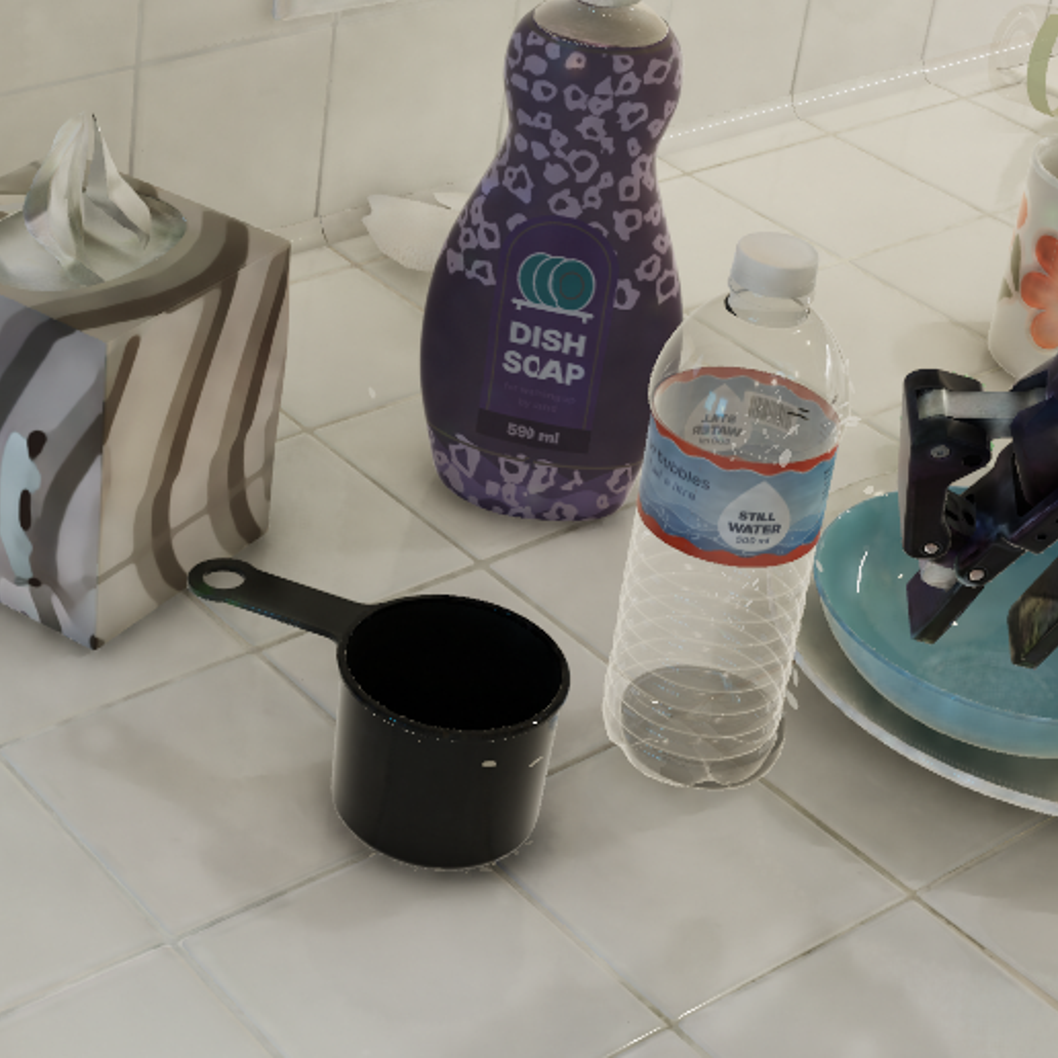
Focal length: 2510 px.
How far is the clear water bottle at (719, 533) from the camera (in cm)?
83.2
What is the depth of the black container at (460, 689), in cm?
83.7
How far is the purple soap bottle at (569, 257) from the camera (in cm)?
97.8
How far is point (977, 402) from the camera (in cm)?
72.1
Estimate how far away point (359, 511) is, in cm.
101.3
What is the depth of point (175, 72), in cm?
112.7
